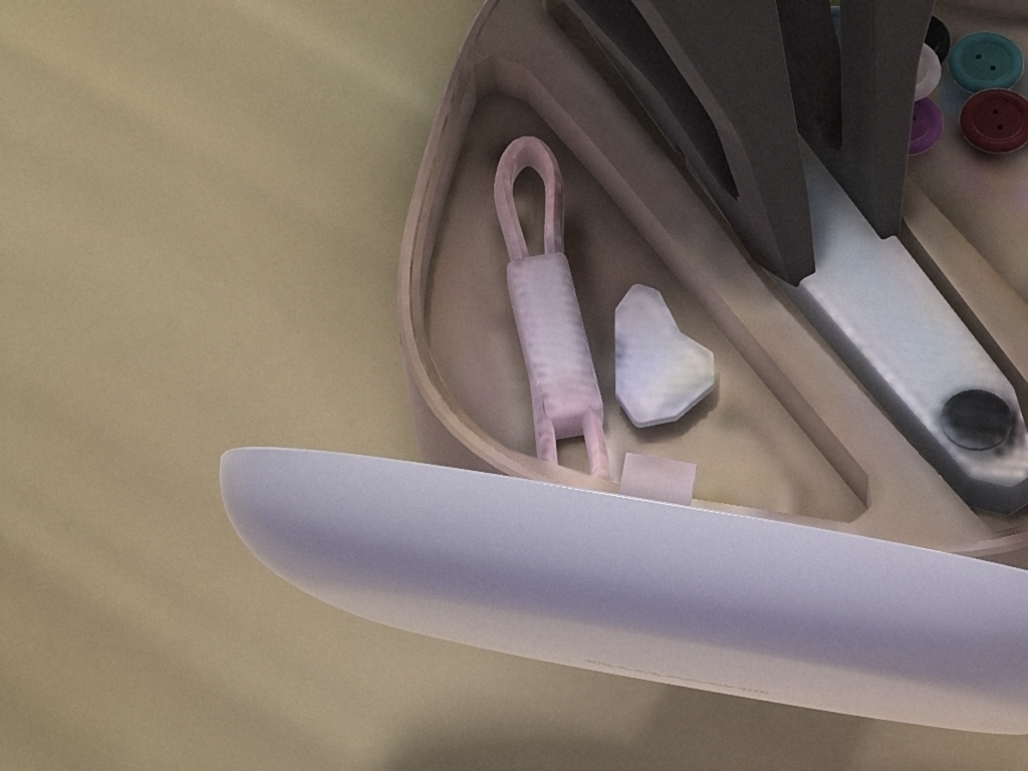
In this image, the depth of the teal button @ (997,52) is roughly 60.6 cm.
Side to side, the width of the teal button @ (997,52) is about 1.1 cm.
